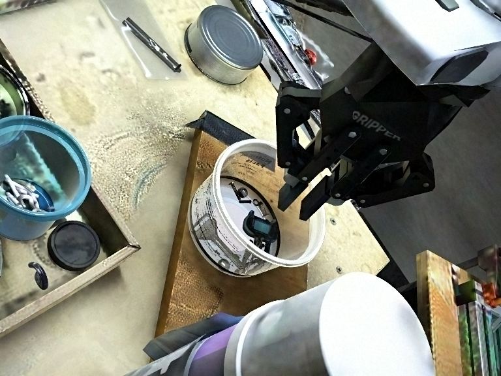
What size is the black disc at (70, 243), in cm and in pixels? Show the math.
Physical size ≈ 3.8 cm
Edges: (55, 227), (91, 264)
Apparent size = √((91 - 55)² + (264 - 227)²) = 52 px
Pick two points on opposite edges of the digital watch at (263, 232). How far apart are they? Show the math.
Physical size ≈ 3.5 cm
Edges: (242, 223), (277, 238)
Apparent size = √((277 - 242)² + (238 - 223)²) = 38 px
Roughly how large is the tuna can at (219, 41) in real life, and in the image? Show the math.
Physical size ≈ 8.3 cm
Edges: (195, 19), (252, 71)
Apparent size = √((252 - 195)² + (71 - 19)²) = 77 px
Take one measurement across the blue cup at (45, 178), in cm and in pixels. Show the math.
Physical size ≈ 7.9 cm
Edges: (45, 119), (45, 231)
Apparent size = 231 - 119 = 112 px
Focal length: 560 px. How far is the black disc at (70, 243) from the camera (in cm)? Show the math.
Depth = focal length · physical size / apparent size = 560 · 3.8 / 52 = 40.9 cm
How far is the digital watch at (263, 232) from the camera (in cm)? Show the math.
Depth = focal length · physical size / apparent size = 560 · 3.5 / 38 = 51.6 cm
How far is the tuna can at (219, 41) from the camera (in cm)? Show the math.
Depth = focal length · physical size / apparent size = 560 · 8.3 / 77 = 60.4 cm
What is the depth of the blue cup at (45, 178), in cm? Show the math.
Depth = focal length · physical size / apparent size = 560 · 7.9 / 112 = 39.5 cm
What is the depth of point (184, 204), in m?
0.506
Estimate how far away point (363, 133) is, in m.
0.379
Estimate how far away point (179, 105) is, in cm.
57.3
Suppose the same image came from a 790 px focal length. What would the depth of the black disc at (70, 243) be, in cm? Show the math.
Depth = focal length · physical size / apparent size = 790 · 3.8 / 52 = 57.7 cm
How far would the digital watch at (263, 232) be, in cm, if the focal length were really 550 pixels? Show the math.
Depth = focal length · physical size / apparent size = 550 · 3.5 / 38 = 50.7 cm
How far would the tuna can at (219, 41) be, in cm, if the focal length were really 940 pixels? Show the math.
Depth = focal length · physical size / apparent size = 940 · 8.3 / 77 = 101.3 cm
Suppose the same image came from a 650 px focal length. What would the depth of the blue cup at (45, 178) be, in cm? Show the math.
Depth = focal length · physical size / apparent size = 650 · 7.9 / 112 = 45.8 cm
